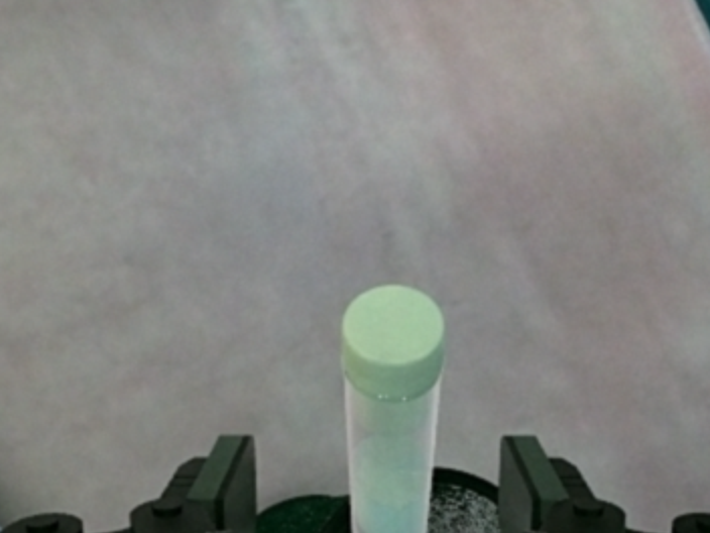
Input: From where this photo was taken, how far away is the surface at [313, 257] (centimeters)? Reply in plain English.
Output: About 37.6 centimeters.
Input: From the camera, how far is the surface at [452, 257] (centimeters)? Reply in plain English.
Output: The camera is 40.3 centimeters from the surface at [452, 257].
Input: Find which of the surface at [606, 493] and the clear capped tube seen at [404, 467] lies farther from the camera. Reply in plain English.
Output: That's the surface at [606, 493].
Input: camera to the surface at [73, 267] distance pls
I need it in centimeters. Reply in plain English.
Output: 33.6 centimeters from the camera.
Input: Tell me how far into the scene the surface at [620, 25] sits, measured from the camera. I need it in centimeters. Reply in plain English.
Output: Approximately 47.7 centimeters.
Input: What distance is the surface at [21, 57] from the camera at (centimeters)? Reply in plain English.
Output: I'd say 35.1 centimeters.
